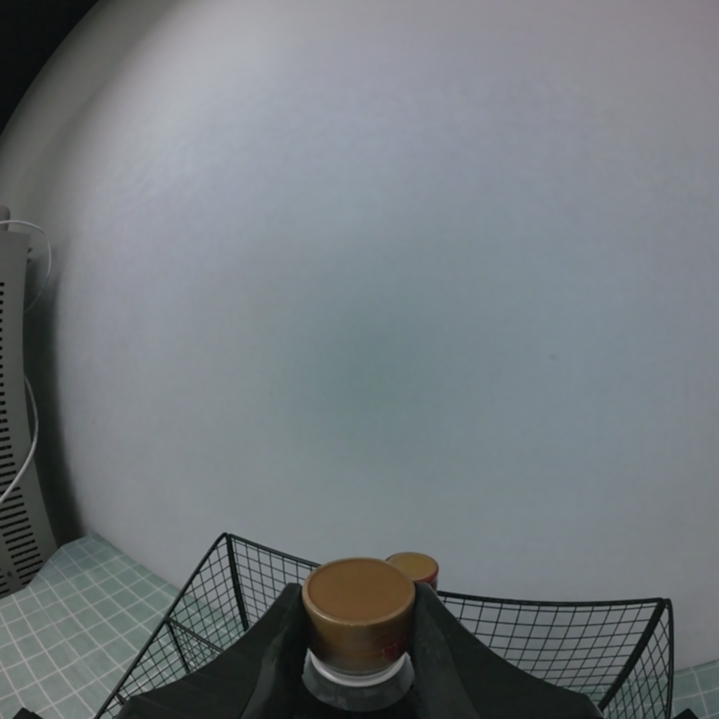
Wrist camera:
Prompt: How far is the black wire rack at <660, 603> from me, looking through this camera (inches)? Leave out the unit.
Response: 5.1

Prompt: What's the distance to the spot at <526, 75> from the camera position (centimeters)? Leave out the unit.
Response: 23.6

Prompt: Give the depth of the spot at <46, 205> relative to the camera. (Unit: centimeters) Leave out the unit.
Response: 61.4

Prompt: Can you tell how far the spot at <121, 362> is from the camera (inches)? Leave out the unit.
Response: 17.7

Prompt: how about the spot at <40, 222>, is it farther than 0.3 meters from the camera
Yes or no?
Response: yes

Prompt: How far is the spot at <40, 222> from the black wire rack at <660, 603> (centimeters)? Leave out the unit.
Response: 130.4

